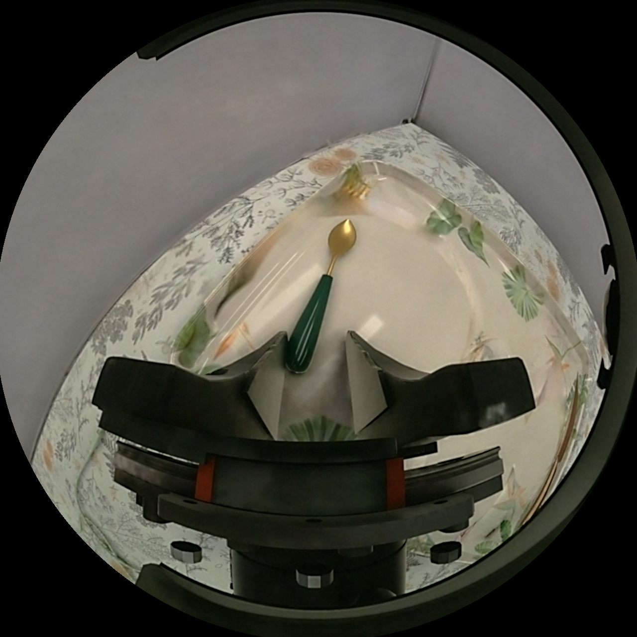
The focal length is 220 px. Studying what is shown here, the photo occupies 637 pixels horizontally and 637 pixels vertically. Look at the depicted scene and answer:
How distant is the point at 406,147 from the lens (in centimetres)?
24.5

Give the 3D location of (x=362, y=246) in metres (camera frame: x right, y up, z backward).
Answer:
(0.038, 0.061, -0.181)

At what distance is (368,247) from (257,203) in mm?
121

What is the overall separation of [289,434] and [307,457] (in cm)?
13.2

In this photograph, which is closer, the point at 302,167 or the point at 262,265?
the point at 262,265

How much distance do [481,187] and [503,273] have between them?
162 mm

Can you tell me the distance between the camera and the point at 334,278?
172 mm

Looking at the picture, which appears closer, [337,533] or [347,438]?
[337,533]

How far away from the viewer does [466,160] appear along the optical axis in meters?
0.250

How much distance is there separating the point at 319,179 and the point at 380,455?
255 millimetres

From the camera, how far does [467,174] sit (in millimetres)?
236

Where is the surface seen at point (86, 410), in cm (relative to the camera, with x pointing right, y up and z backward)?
(-26.0, -10.3, -13.5)

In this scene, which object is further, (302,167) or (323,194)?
(302,167)

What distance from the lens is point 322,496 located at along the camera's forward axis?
0.023 m

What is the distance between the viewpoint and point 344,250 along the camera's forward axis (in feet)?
0.575

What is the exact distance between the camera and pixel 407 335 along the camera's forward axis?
0.528ft

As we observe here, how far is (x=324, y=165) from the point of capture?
8.70 inches

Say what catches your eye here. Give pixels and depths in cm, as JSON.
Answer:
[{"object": "spoon", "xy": [297, 363], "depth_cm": 14.2}]
